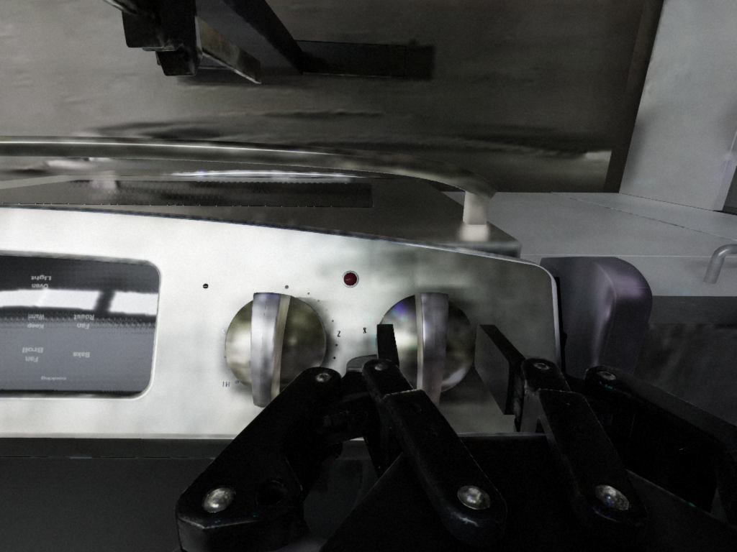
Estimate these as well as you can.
hey which is further back, the spot at pixel 333,459 or the spot at pixel 600,84
Answer in a sentence.
Answer: Of the spot at pixel 333,459 and the spot at pixel 600,84, the one farther from the camera is the spot at pixel 600,84.
hey which is further back, the spot at pixel 594,90 or the spot at pixel 37,533
Answer in a sentence.
Answer: Of the spot at pixel 594,90 and the spot at pixel 37,533, the one farther from the camera is the spot at pixel 594,90.
hey which is further back, the spot at pixel 504,273 or the spot at pixel 680,435
Answer in a sentence.
Answer: Of the spot at pixel 504,273 and the spot at pixel 680,435, the one farther from the camera is the spot at pixel 504,273.
what is distance of the spot at pixel 239,225 to the camera
Answer in inches. Answer in a sentence.
Answer: The camera sees the spot at pixel 239,225 at a depth of 8.3 in.
What's the spatial distance between the spot at pixel 594,90 and the spot at pixel 239,225, in inches? Answer in a sentence.
Answer: In the real scene, the spot at pixel 594,90 and the spot at pixel 239,225 are separated by 44.2 in, point to point.
